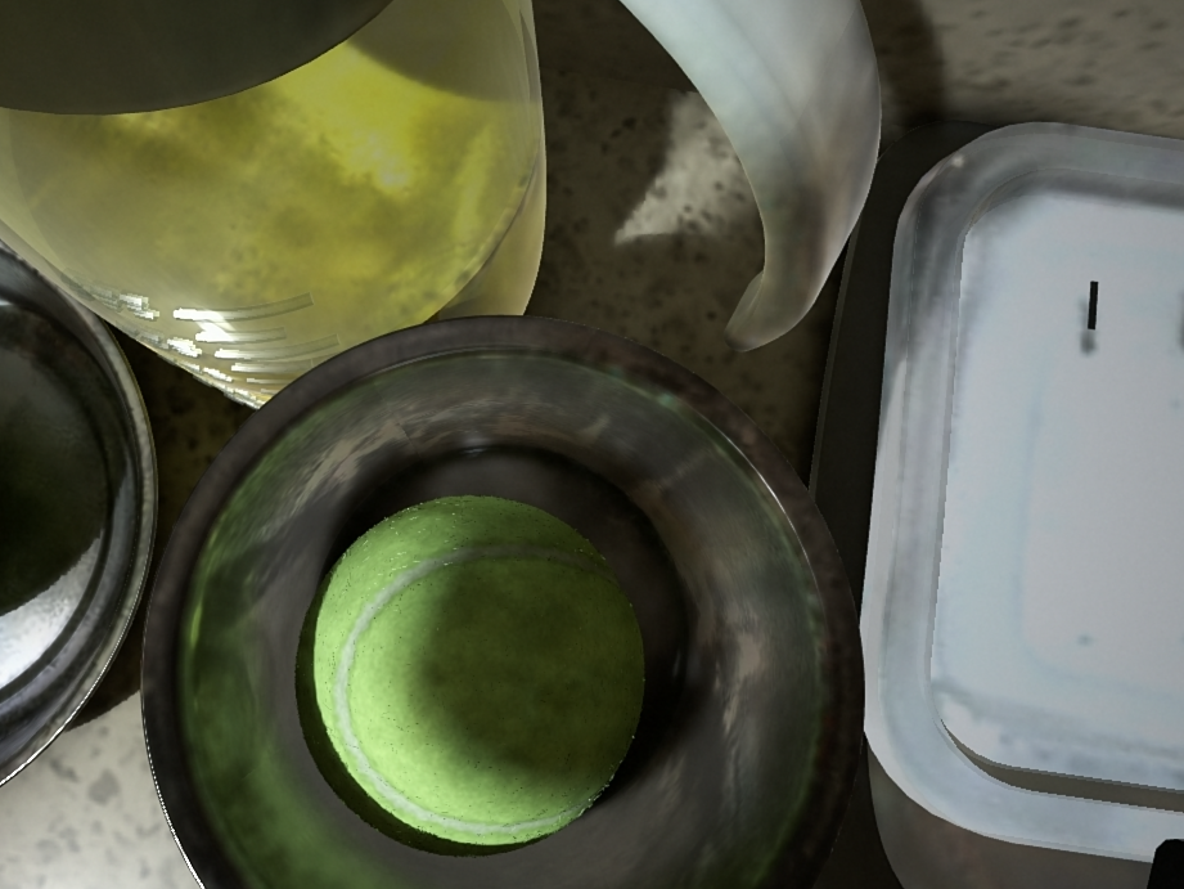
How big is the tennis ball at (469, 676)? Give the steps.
Actual size ≈ 6.1 cm
Endpoints: (469, 495), (469, 855)
Size in pixels = 855 - 495 = 360 px
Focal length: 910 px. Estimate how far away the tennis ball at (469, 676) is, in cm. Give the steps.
Depth = focal length * actual size / size in pixels = 910 * 6.1 / 360 = 15.4 cm
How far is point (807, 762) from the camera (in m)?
0.134
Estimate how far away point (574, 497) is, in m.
0.213
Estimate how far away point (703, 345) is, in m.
0.222
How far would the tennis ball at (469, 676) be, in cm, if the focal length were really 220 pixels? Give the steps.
Depth = focal length * actual size / size in pixels = 220 * 6.1 / 360 = 3.7 cm
